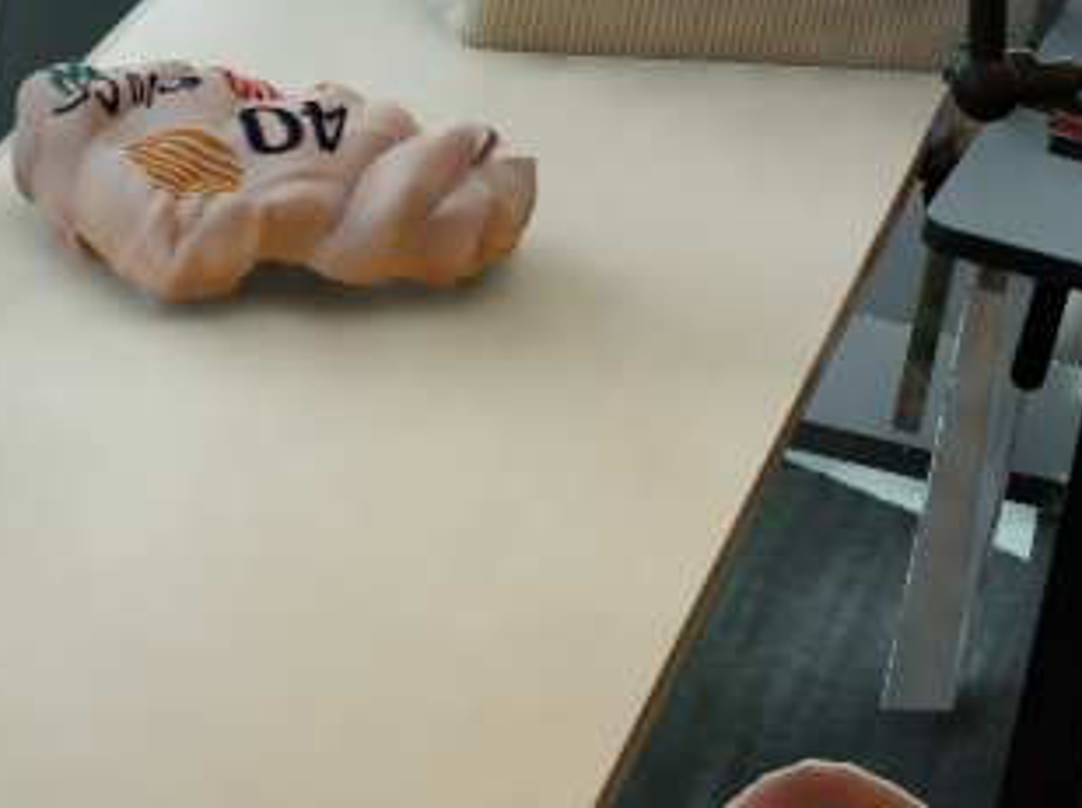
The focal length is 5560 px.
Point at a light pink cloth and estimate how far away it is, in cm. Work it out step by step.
Location: (89, 145)
Opposite edges: (14, 180), (535, 180)
Size in pixels = 535 - 14 = 521 px
Real size ≈ 27.1 cm
Distance = focal length × real size / size in pixels = 5560 × 27.1 / 521 = 289.2 cm
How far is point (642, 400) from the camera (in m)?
2.81
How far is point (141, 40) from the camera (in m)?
3.17
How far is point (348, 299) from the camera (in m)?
2.86
